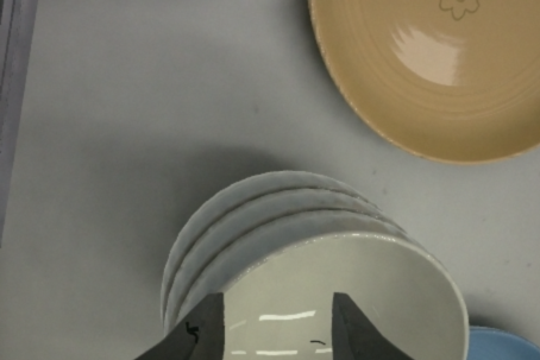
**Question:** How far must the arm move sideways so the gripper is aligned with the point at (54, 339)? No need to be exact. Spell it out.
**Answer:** left twelve centimetres

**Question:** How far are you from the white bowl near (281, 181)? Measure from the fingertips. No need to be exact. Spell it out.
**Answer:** ten centimetres

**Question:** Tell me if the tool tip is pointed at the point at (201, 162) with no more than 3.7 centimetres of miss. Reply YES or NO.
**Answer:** NO

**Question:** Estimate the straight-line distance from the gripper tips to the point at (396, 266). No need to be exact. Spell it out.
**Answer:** twelve centimetres

